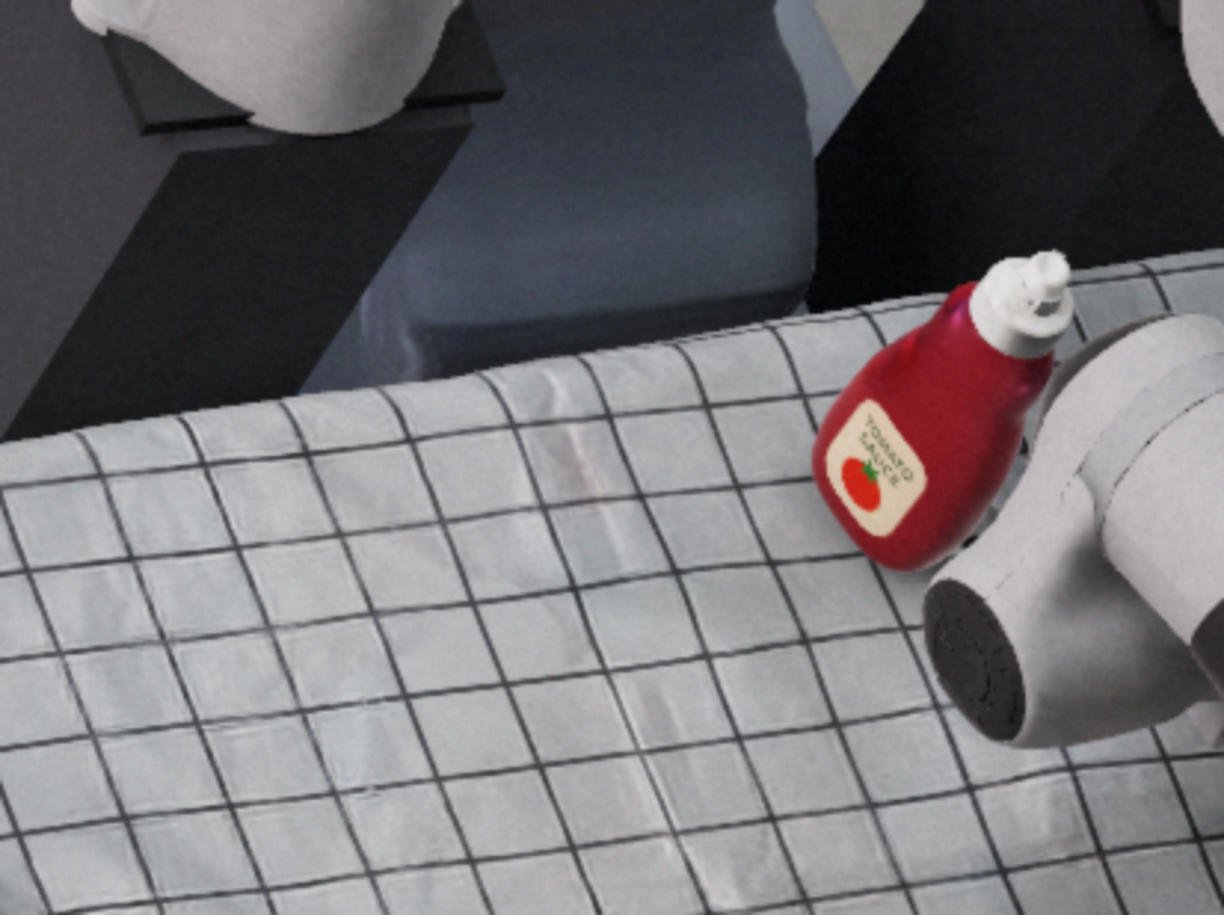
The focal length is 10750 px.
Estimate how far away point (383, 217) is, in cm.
448.7
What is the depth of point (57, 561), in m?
4.24
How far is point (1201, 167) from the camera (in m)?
4.72
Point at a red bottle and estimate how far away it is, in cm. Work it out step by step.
Pixel: (961, 436)
Opposite edges: (865, 366), (1001, 491)
Size in pixels = √((1001 − 865)² + (491 − 366)²) = 185 px
True size ≈ 7.5 cm
Distance = focal length × true size / size in pixels = 10750 × 7.5 / 185 = 435.8 cm
